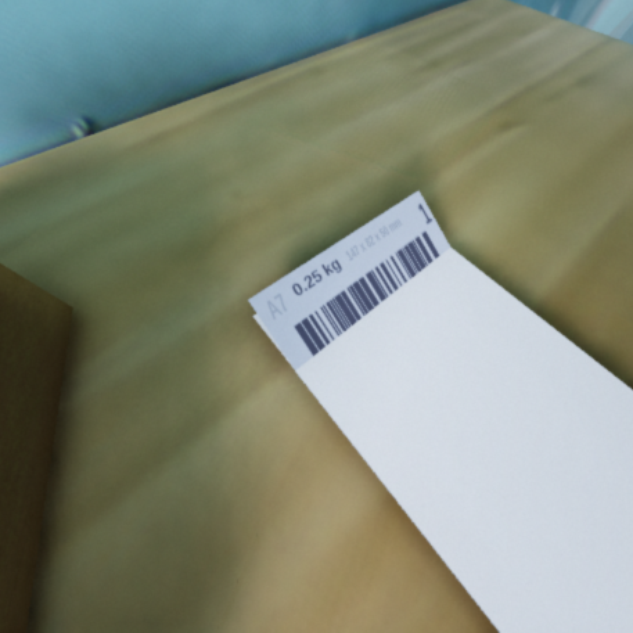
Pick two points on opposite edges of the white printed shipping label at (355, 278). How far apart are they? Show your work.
Actual size ≈ 2.5 cm
Edge pixels: (333, 245), (374, 307)
Apparent size = √((374 - 333)² + (307 - 245)²) = 74 px
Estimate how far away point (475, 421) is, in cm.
7.5
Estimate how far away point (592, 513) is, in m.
0.066
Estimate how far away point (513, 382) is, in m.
0.080
